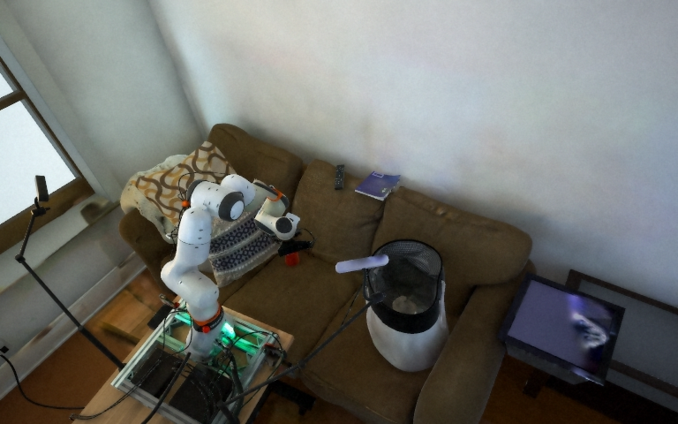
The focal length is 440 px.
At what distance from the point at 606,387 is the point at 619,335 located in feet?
1.496

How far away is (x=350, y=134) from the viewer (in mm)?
2308

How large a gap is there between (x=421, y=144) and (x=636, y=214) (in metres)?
0.918

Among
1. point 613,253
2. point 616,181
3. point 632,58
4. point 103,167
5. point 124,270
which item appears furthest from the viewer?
point 124,270

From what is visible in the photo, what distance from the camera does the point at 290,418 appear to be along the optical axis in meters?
2.326

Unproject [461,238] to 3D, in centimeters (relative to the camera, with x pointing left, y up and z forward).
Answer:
(-54.0, -11.9, 194.5)

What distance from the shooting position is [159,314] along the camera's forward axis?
194.3 cm

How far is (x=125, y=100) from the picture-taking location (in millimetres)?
2572

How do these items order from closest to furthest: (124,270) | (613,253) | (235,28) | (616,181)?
(616,181) < (613,253) < (235,28) < (124,270)

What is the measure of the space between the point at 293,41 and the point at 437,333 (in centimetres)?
147.8

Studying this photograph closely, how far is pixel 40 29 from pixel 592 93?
239.8 centimetres

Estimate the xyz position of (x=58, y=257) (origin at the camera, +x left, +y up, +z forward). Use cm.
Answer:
(163.6, -26.5, 257.2)

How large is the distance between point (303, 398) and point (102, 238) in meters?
1.603

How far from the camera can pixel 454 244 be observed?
1.957 m

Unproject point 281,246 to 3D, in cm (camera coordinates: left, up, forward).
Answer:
(26.3, -15.9, 200.8)

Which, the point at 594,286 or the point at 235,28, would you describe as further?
the point at 235,28

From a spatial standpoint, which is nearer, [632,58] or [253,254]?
[632,58]

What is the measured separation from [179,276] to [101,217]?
55.41 inches

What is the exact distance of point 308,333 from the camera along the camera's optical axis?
6.984ft

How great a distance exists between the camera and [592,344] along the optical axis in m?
1.630

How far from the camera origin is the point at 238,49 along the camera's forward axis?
2339mm

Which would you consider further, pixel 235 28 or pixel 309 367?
pixel 235 28

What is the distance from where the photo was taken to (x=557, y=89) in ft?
5.158
